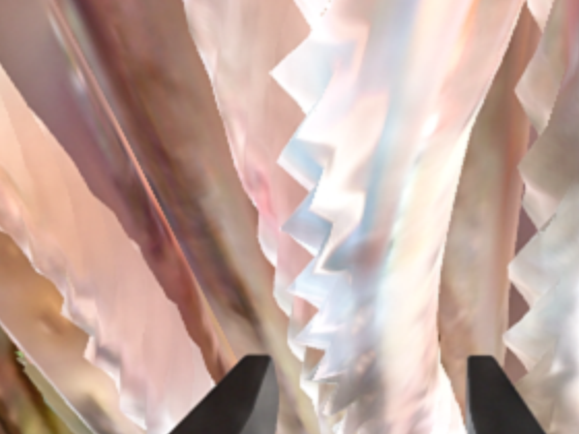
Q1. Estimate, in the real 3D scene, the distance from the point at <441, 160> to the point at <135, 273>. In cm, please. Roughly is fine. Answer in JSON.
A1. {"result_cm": 7}

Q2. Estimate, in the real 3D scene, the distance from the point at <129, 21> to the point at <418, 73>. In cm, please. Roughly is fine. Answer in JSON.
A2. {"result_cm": 5}

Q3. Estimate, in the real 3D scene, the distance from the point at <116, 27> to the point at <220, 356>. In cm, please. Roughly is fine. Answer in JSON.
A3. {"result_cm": 8}

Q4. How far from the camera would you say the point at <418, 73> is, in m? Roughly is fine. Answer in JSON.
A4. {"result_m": 0.07}

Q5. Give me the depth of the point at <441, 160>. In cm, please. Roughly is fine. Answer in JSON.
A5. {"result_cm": 8}

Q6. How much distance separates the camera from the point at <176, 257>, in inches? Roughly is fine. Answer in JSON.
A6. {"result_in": 6}

